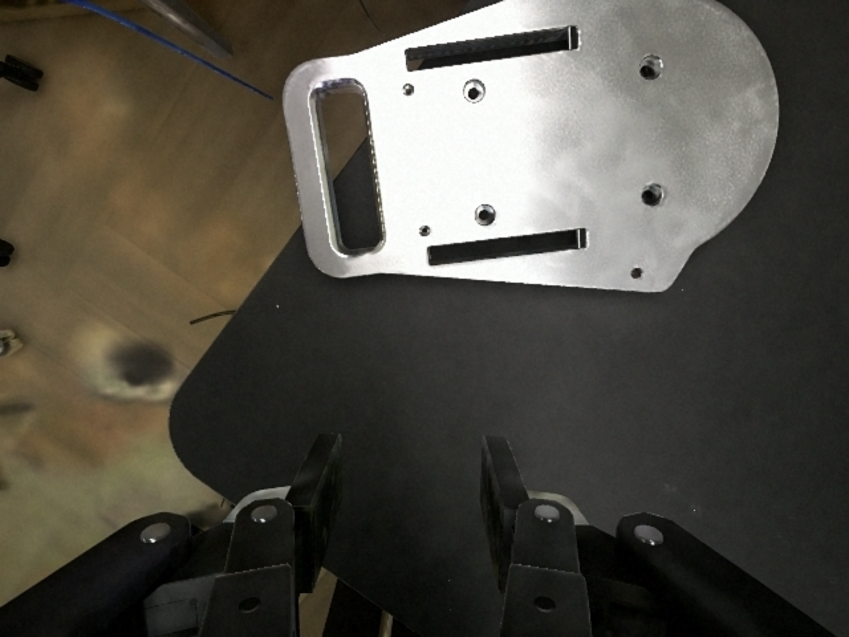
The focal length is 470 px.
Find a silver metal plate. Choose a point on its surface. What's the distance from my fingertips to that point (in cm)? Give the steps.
Where the fingertips would meet: pixel (411, 463), depth ≈ 14.1 cm
Silver metal plate: pixel (702, 153), depth ≈ 27.5 cm
Forward = object depth - fingertip depth = 27.5 - 14.1 = 13.4 cm
Right of the fingertips ≈ 16.6 cm
Down from the fingertips ≈ -14.0 cm
Distance = √(forward² + right² + down²) = √(13.4² + 16.6² + (-14.0)²) = 25.5 cm
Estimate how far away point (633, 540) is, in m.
0.085
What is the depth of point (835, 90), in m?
0.285
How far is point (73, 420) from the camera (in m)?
1.176
